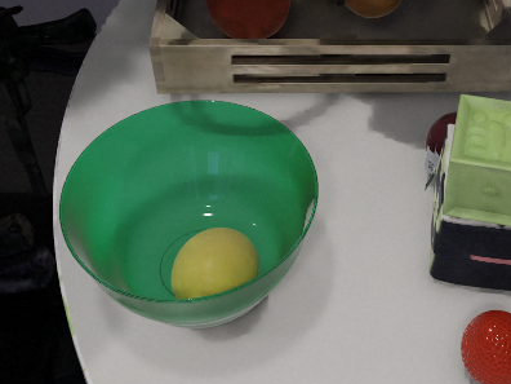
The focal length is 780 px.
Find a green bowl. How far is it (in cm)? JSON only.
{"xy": [201, 173], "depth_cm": 54.5}
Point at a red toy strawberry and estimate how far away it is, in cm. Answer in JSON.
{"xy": [505, 349], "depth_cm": 45.3}
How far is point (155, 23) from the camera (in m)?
0.620
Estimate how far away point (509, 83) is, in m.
0.659
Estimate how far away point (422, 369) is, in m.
0.486
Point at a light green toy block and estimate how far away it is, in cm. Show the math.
Pixel: (496, 190)
Endpoints: (488, 222), (508, 100)
Apparent span = sqrt((508 - 488)^2 + (222 - 100)^2) = 124 px
Real span ≈ 7.4 cm
Depth = focal length * real span / apparent span = 780 * 7.4 / 124 = 46.5 cm
